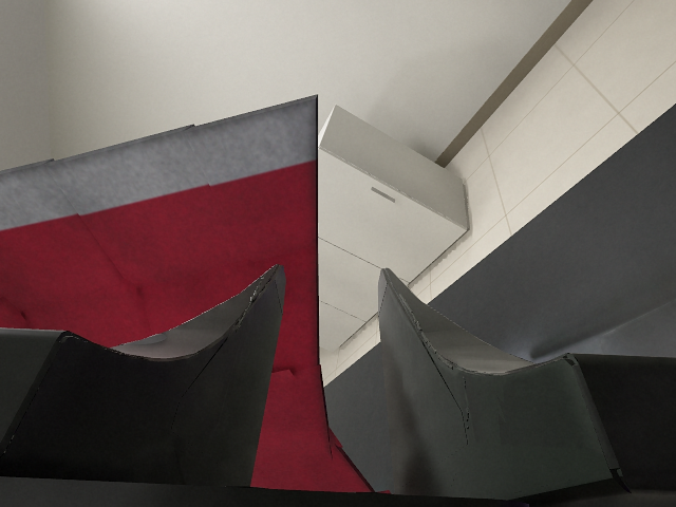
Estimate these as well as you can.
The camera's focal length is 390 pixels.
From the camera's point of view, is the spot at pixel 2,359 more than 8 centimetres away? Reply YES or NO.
NO.
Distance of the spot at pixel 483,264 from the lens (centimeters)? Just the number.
60.5
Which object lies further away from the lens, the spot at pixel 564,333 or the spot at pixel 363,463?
spot at pixel 363,463
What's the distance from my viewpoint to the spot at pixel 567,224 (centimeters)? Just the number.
48.2
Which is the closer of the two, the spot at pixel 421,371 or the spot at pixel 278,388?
spot at pixel 421,371
